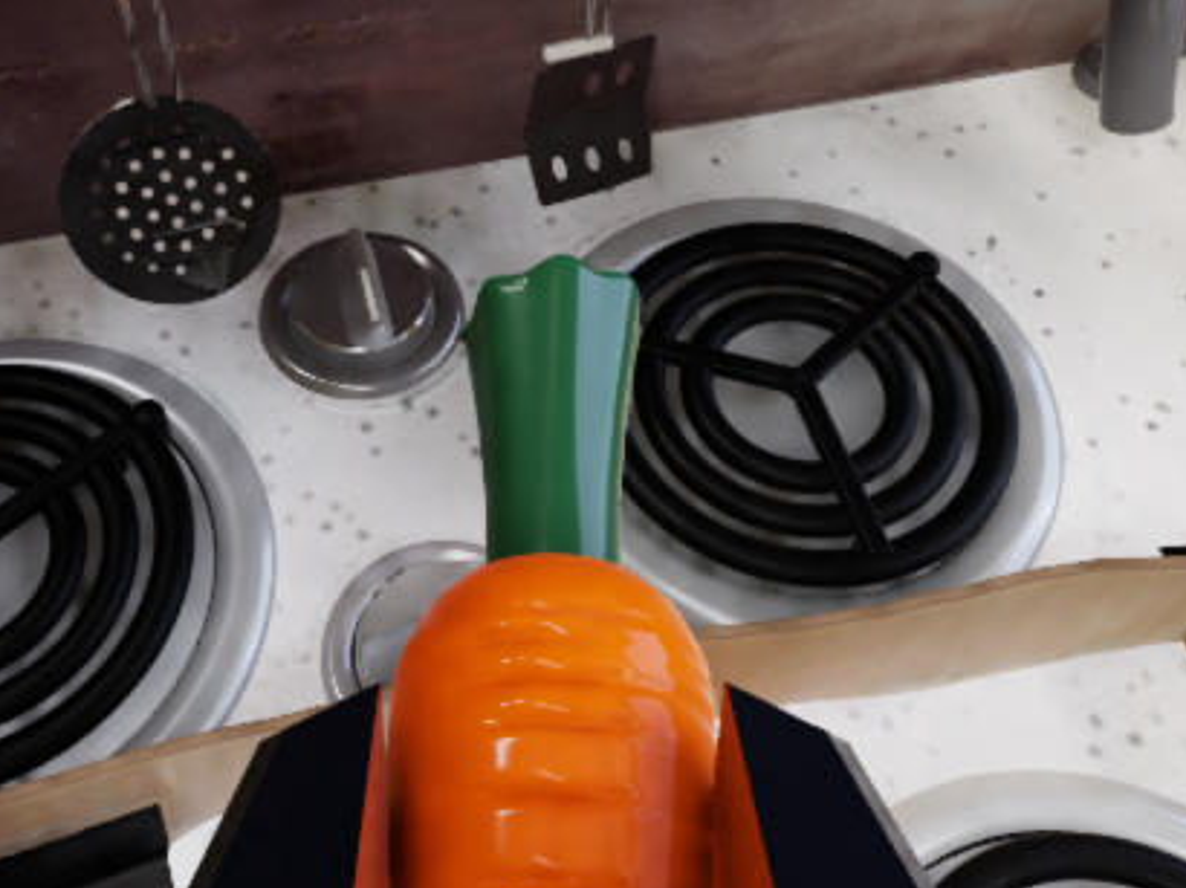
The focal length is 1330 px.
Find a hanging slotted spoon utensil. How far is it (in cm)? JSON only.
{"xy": [160, 180], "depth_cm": 30.1}
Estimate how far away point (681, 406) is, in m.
0.342
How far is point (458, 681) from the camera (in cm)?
11.1
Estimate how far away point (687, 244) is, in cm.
35.9
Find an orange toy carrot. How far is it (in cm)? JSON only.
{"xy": [606, 681], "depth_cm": 10.9}
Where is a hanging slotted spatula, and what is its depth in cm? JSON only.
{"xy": [614, 108], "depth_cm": 32.1}
